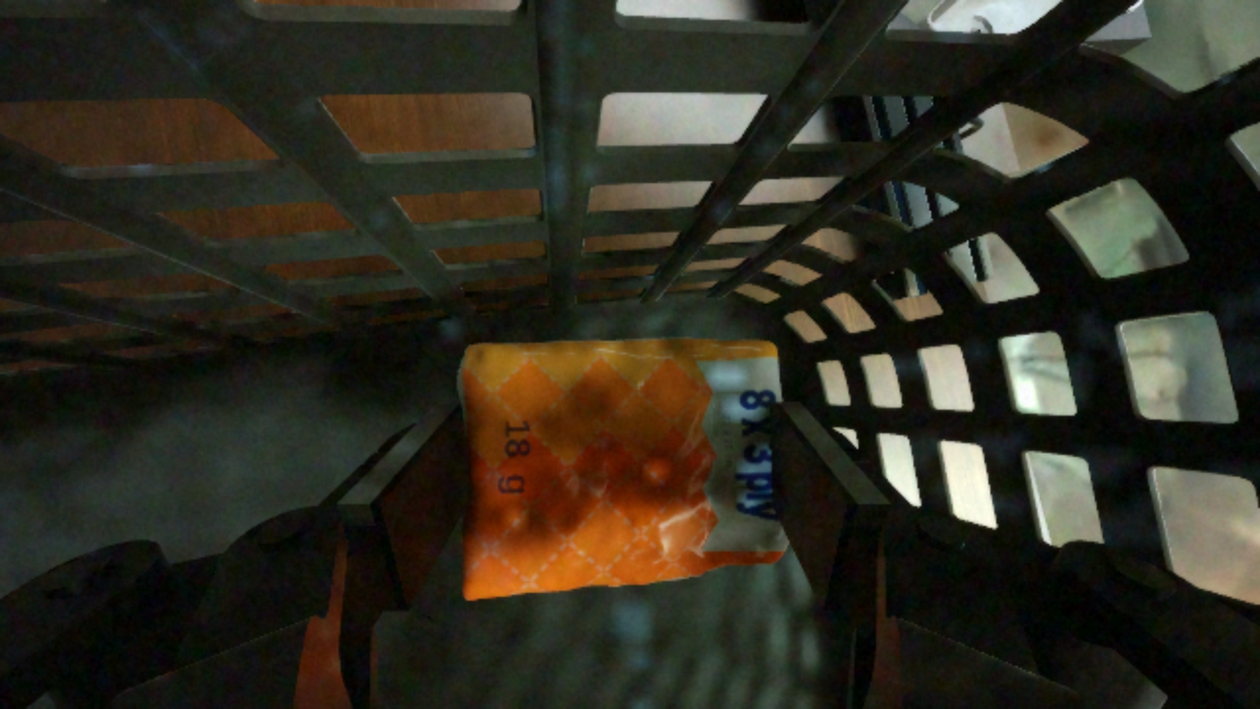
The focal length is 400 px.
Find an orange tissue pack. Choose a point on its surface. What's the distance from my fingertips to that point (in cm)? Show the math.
Where the fingertips would meet: pixel (619, 436), depth ≈ 9.8 cm
Orange tissue pack: pixel (579, 436), depth ≈ 8.3 cm
Ahead = object depth - fingertip depth = 8.3 - 9.8 = -1.5 cm
Right of the fingertips ≈ -0.8 cm
Down from the fingertips ≈ -0.3 cm
Distance = √(ahead² + right² + down²) = √((-1.5)² + (-0.8)² + (-0.3)²) = 1.7 cm
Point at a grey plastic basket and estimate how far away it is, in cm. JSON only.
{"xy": [225, 404], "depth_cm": 14.9}
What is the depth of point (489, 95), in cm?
20.4
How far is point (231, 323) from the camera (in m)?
0.114
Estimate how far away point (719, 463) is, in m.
0.089
